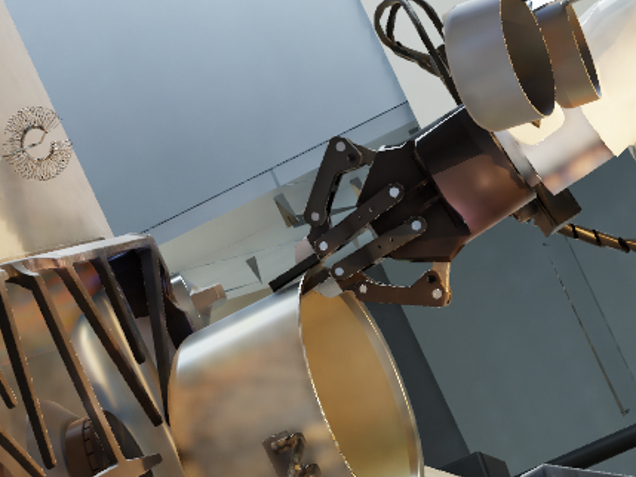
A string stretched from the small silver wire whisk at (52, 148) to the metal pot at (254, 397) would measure 25 cm.
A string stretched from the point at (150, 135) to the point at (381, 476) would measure 134 cm.
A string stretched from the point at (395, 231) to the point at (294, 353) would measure 11 cm.
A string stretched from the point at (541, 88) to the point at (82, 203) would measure 57 cm.
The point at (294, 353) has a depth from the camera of 234 cm.
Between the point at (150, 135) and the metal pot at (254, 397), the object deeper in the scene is the point at (150, 135).
